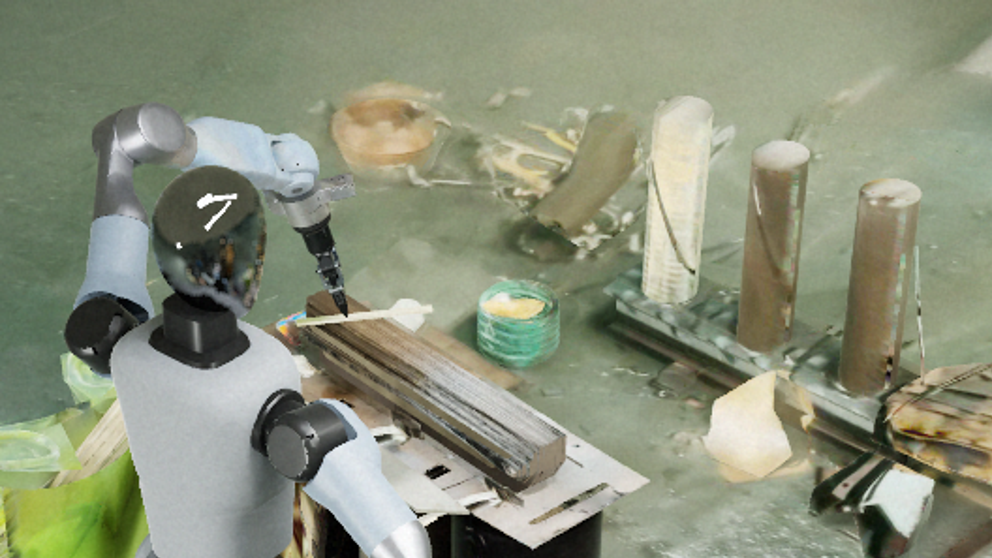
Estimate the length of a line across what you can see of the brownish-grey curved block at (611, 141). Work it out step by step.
Physical size ≈ 19.4 cm
Opposite edges: (598, 180), (624, 103)
Apparent size = √((624 − 598)² + (180 − 103)²) = 81 px
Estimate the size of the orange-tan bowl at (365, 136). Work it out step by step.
Physical size ≈ 26.8 cm
Opposite edges: (334, 139), (445, 139)
Apparent size = 445 − 334 = 111 px
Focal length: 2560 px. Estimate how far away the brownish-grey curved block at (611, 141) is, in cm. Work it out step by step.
Depth = focal length × physical size ÷ apparent size = 2560 × 19.4 ÷ 81 = 613.1 cm
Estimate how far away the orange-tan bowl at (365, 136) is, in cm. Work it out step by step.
Depth = focal length × physical size ÷ apparent size = 2560 × 26.8 ÷ 111 = 618.1 cm
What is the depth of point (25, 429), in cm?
472.9
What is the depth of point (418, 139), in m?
6.393
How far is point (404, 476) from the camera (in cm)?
425.4
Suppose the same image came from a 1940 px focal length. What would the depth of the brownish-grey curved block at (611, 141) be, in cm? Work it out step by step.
Depth = focal length × physical size ÷ apparent size = 1940 × 19.4 ÷ 81 = 464.6 cm
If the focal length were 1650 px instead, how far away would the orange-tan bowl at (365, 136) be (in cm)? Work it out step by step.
Depth = focal length × physical size ÷ apparent size = 1650 × 26.8 ÷ 111 = 398.4 cm
